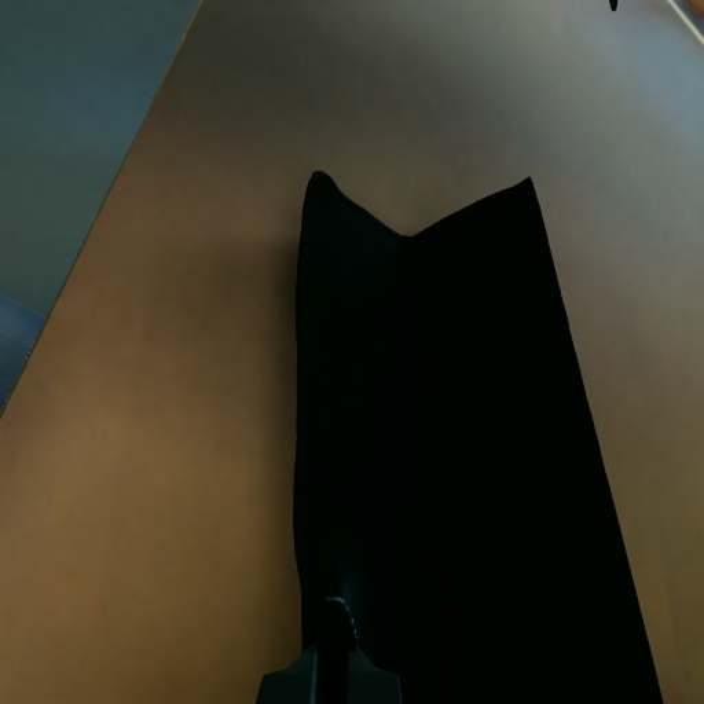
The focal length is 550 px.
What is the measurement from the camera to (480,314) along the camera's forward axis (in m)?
0.281

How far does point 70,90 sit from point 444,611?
1.393m

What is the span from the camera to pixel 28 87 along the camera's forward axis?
119.6 centimetres

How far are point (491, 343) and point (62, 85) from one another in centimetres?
133.7

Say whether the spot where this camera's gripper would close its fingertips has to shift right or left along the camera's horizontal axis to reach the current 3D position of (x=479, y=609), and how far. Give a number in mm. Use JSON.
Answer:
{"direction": "right", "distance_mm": 57}

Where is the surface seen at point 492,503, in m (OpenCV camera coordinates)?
(0.060, 0.065, 0.237)

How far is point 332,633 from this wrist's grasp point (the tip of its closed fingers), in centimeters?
1.5

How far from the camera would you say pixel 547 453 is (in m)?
0.233

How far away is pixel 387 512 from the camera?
0.776 feet

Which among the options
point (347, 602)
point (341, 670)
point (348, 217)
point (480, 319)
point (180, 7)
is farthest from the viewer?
point (180, 7)

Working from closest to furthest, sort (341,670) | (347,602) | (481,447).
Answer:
1. (341,670)
2. (347,602)
3. (481,447)

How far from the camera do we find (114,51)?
4.421ft

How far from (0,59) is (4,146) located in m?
0.251

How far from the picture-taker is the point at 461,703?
217mm

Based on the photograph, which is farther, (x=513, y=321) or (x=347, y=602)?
(x=513, y=321)

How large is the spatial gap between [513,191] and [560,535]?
17.9 cm

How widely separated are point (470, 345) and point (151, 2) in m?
1.642

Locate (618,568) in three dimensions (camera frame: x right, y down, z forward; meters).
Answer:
(0.097, 0.079, 0.201)

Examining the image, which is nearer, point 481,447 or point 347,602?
point 347,602

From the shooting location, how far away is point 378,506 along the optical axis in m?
0.234

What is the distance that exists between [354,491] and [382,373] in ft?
0.218

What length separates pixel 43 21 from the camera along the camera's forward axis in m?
1.301

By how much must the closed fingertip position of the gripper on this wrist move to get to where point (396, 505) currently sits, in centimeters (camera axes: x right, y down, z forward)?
(2.5, -2.9, 6.8)

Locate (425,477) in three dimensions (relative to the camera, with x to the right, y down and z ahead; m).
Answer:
(0.035, 0.060, 0.265)

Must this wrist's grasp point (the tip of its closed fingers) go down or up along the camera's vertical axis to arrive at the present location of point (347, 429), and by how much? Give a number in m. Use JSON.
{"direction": "up", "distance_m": 0.062}

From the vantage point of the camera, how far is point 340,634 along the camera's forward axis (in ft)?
0.537

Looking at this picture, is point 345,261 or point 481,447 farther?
point 345,261
